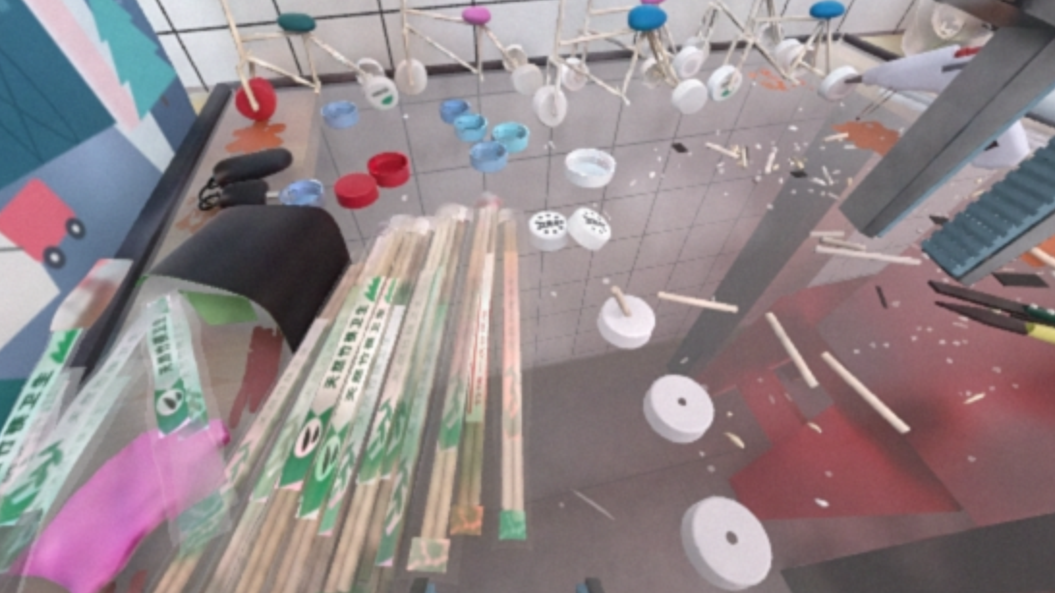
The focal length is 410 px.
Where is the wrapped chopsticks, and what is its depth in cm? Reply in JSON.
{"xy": [356, 423], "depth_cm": 18.7}
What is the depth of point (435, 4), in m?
0.437
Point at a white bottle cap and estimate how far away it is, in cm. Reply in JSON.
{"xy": [710, 528], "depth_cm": 16.0}
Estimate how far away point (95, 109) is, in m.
0.278
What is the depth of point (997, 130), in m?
0.118
